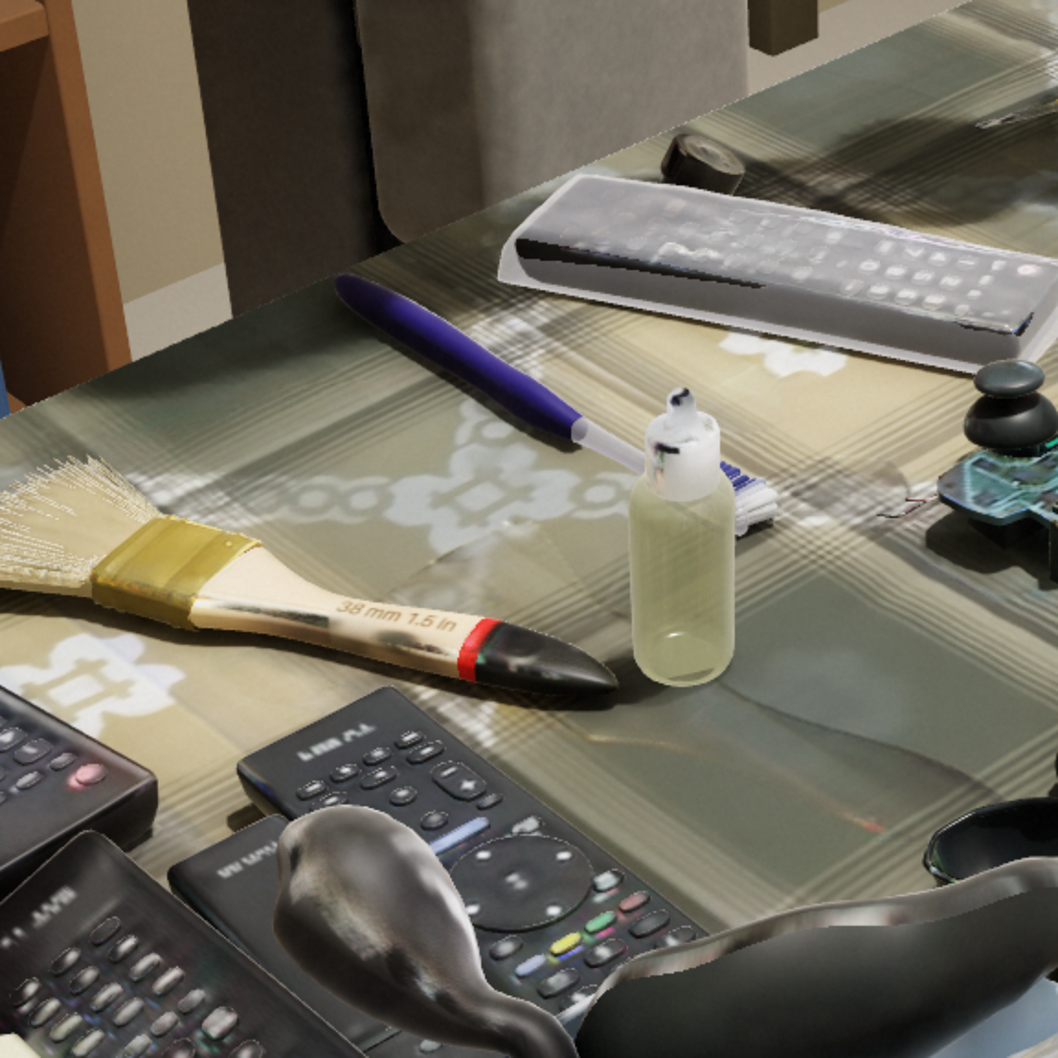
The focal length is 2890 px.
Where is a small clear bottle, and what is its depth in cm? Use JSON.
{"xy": [700, 605], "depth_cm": 72.4}
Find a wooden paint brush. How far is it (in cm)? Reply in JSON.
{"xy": [168, 583], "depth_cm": 76.3}
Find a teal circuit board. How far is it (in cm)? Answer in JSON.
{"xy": [1001, 487], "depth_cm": 78.0}
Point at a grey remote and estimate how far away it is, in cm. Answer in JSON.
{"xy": [989, 315], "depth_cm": 85.3}
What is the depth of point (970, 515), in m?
0.773
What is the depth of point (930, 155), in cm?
98.1
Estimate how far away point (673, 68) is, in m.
1.224
